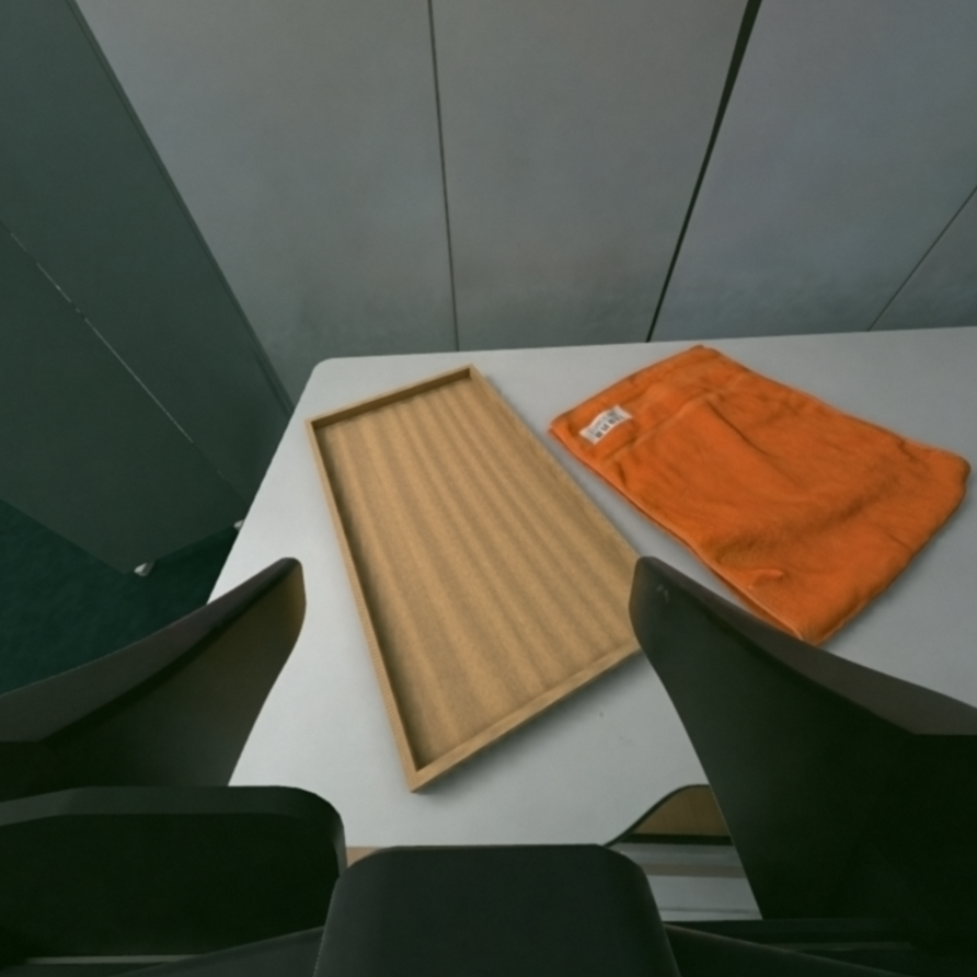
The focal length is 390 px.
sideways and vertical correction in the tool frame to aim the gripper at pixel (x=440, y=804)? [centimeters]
Left by 1.9 centimeters and down by 25.8 centimeters.
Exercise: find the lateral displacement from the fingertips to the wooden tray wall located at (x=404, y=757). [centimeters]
Left by 4.5 centimeters.
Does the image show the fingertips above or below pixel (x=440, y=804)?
Above.
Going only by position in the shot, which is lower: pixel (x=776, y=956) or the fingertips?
Pixel (x=776, y=956).
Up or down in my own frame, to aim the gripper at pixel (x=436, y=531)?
Down.
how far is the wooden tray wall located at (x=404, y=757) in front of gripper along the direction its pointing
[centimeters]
10.6 centimeters.
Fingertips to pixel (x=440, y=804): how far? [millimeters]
276 millimeters.
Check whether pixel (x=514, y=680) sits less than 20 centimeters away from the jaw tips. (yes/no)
No.
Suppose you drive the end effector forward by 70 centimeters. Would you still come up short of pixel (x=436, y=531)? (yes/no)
No.
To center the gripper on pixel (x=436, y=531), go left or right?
Left.
